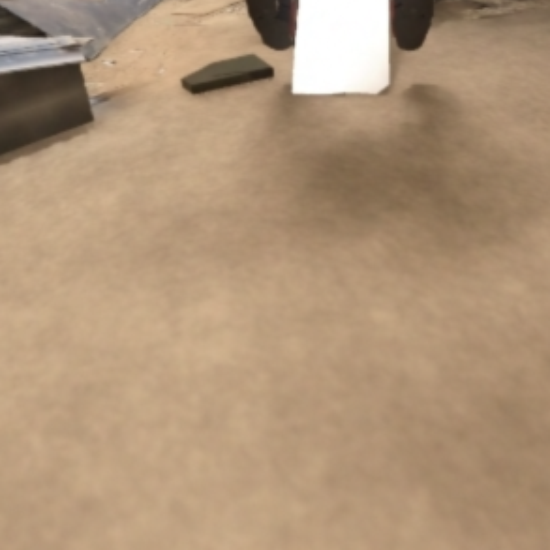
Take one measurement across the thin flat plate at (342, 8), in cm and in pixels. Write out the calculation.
True size ≈ 9.7 cm
Edges: (298, 26), (388, 26)
Size in pixels = 388 - 298 = 90 px
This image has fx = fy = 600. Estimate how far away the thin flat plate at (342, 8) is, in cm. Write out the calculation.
Distance = focal length · true size / size in pixels = 600 · 9.7 / 90 = 64.7 cm
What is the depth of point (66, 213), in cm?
46.1
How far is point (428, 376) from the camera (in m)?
0.303
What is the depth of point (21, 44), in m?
0.602
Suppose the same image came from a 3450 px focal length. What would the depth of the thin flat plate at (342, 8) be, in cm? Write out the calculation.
Distance = focal length · true size / size in pixels = 3450 · 9.7 / 90 = 371.8 cm
